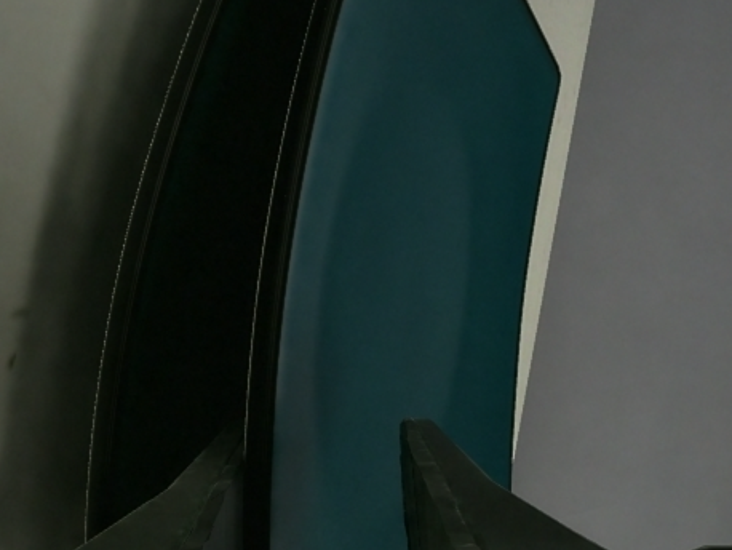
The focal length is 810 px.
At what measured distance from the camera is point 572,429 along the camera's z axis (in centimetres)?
44.3

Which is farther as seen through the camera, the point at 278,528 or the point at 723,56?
the point at 723,56

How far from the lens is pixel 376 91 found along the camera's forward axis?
6.75 inches

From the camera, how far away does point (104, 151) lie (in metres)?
0.140

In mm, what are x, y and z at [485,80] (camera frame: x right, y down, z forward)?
(35, -57, 238)

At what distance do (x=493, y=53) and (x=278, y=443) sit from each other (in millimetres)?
150

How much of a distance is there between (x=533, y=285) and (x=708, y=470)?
0.127 metres

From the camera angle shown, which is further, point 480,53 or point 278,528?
point 480,53

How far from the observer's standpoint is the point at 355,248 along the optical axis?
172mm

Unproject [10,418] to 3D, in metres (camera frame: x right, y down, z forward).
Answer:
(-0.058, 0.024, 0.131)

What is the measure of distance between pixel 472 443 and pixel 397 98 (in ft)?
0.421

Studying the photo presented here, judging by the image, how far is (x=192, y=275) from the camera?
147mm

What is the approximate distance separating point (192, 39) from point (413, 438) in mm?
72

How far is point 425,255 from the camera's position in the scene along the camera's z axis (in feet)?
0.717

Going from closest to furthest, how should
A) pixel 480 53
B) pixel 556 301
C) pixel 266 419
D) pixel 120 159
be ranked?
pixel 266 419 → pixel 120 159 → pixel 480 53 → pixel 556 301

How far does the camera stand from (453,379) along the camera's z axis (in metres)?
0.255

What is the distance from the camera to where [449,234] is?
0.779ft

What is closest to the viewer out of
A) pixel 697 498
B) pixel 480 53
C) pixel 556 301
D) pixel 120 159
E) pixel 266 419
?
pixel 266 419

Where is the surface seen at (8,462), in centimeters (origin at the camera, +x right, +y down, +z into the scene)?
(-5.9, 3.1, 13.2)

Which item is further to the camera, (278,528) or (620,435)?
(620,435)

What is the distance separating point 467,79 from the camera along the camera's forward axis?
0.227 meters

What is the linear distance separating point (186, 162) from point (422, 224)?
94 mm

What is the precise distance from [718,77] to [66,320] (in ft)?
1.259
